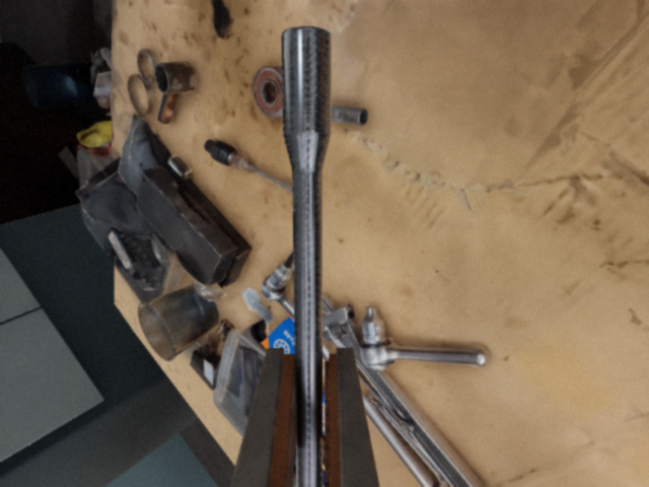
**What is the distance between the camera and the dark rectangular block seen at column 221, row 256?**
As far as I can tell, the dark rectangular block seen at column 221, row 256 is 422 millimeters from the camera.

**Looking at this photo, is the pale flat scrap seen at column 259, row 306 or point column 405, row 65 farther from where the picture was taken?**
Between the pale flat scrap seen at column 259, row 306 and point column 405, row 65, the object deeper in the scene is the pale flat scrap seen at column 259, row 306.

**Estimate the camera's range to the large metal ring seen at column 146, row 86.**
The z-distance from the camera to the large metal ring seen at column 146, row 86 is 475 millimeters.

